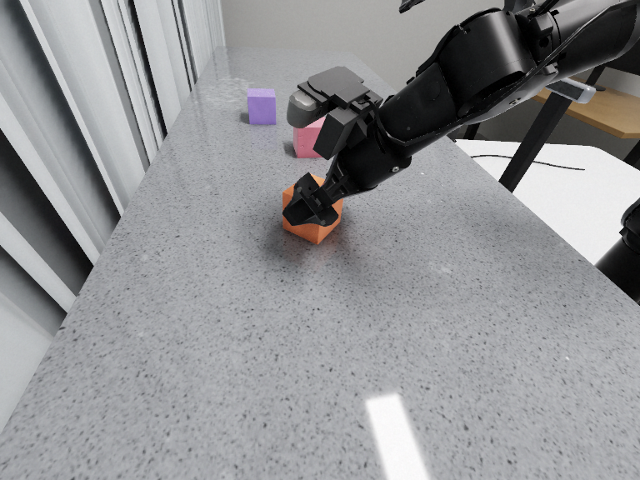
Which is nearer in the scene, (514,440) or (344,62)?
(514,440)

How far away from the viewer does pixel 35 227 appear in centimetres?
32.8

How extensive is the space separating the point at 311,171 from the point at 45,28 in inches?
14.79

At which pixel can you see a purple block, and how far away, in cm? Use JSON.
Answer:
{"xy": [261, 108], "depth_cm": 66.4}

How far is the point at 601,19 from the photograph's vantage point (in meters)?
0.196

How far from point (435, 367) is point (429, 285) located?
103mm

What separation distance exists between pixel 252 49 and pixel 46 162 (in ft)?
4.192

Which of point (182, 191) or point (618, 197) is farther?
point (618, 197)

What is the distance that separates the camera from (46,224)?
1.132 ft

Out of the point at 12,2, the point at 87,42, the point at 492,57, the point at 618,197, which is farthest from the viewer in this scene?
the point at 618,197

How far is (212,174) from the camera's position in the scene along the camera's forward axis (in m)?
0.509

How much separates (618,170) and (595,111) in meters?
0.913

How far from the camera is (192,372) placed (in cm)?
26.0

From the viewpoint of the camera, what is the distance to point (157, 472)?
0.208 m

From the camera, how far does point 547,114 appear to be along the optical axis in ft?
1.850

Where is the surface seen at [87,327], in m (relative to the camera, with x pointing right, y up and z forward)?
(-0.224, -0.085, 0.284)

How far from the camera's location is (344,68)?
30.4cm

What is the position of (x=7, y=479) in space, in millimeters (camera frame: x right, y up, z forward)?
(-212, -162, 199)
